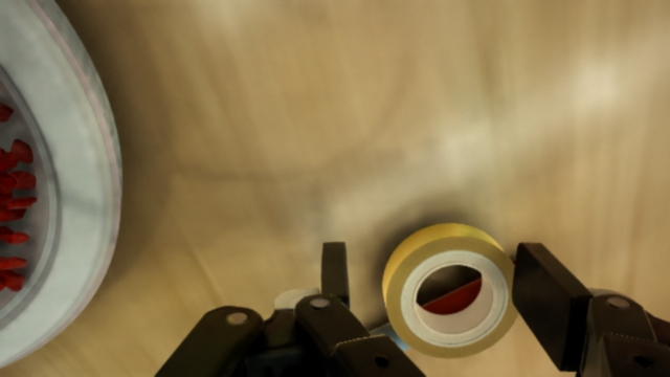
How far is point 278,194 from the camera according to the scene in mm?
162

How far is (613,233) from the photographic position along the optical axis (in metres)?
0.196

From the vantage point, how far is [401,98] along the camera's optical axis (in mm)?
151

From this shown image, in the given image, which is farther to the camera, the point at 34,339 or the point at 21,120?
the point at 34,339

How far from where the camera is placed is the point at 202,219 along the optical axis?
6.39 inches

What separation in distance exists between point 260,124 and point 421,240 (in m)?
0.066

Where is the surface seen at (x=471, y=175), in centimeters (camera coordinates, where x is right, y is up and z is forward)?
(4.6, 0.4, 17.0)

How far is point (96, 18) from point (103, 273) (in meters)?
0.067

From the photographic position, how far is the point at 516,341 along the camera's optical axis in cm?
22.2

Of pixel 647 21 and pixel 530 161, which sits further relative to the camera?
pixel 530 161

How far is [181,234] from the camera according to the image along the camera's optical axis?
0.538ft

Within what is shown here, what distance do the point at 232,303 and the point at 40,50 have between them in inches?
4.24

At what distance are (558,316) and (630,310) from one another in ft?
0.068

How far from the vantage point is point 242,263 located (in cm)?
17.4

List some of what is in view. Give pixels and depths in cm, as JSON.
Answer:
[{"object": "white plate", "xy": [66, 43], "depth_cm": 10.8}]

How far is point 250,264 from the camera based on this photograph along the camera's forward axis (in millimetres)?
175

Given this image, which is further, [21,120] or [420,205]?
[420,205]

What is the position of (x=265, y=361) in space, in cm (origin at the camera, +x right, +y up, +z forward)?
(-1.5, -3.7, 10.9)
